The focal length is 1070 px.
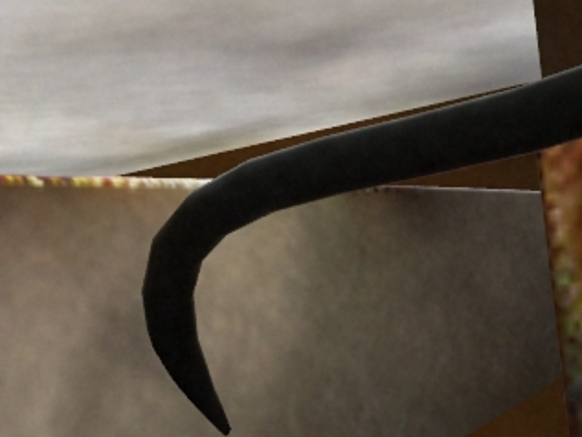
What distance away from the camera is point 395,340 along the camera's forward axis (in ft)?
0.948

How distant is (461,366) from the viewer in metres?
0.315

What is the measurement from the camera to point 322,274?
0.881ft

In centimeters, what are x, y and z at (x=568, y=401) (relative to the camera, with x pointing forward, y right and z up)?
(17.1, 4.5, -3.0)

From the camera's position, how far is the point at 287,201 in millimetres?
181

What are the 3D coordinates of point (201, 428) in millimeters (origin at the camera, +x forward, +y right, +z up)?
(221, -19, -44)

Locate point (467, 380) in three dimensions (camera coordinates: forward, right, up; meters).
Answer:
(0.316, 0.053, -0.048)

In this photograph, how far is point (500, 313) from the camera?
34.3 centimetres

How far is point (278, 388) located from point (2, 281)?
0.251 ft

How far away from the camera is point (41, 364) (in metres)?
0.193

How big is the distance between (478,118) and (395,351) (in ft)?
0.452

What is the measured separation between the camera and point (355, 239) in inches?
11.19

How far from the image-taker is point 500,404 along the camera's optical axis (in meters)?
0.329

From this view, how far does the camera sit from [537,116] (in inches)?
6.09
